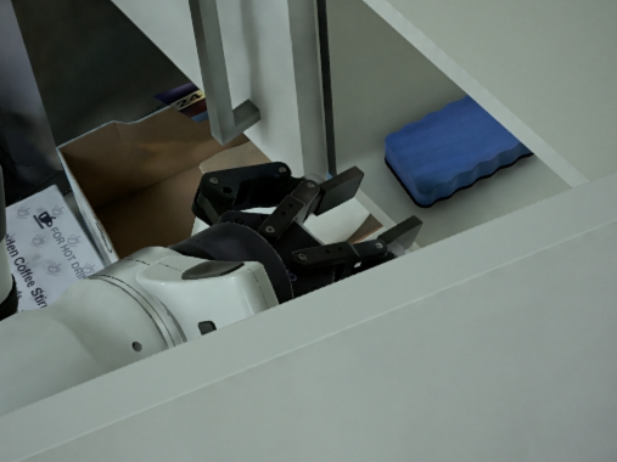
(1) How far away does the spot at pixel [594, 331] sit from the point where this was shot?
Solution: about 27.0 in
(2) Could you check which is nearer to the camera, the spot at pixel [362, 96] or the spot at pixel [454, 48]?
Solution: the spot at pixel [454, 48]
(3) Which is closer: the spot at pixel [201, 383], the spot at pixel [139, 242]?
Solution: the spot at pixel [201, 383]
(4) Distance between the spot at pixel [594, 331] and the spot at pixel [201, 383] please
Solution: about 7.1 in
(5) So how far is the spot at pixel [362, 96] from the spot at pixel [237, 348]?
Solution: about 23.6 in
(6) For this image, determine the depth of the spot at pixel [224, 123].
Solution: about 44.1 in
